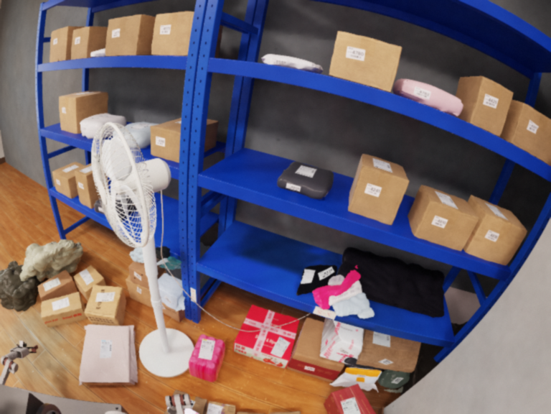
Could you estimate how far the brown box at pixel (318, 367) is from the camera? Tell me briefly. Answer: Roughly 132.2cm from the viewpoint.
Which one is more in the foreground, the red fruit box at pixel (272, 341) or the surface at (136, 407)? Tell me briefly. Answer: The surface at (136, 407), by the look of it.
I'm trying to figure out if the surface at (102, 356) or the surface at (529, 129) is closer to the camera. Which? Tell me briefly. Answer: The surface at (529, 129).
